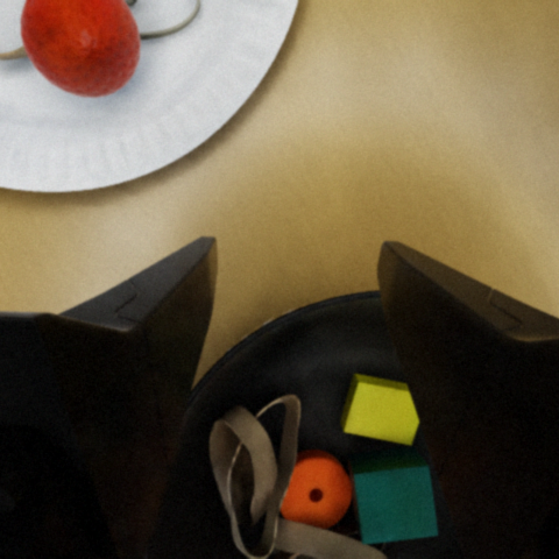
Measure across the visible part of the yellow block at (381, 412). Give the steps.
Physical size ≈ 2.8 cm
Opposite edges: (376, 438), (388, 379)
Size in the image = √((388 - 376)² + (438 - 379)²) = 60 px
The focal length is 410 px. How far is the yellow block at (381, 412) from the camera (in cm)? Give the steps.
Distance = focal length · physical size / size in the image = 410 · 2.8 / 60 = 19.1 cm
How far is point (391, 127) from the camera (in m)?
0.196
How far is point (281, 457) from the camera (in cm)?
19.5
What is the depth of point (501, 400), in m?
0.062
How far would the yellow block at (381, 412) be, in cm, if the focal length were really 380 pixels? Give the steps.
Distance = focal length · physical size / size in the image = 380 · 2.8 / 60 = 17.7 cm
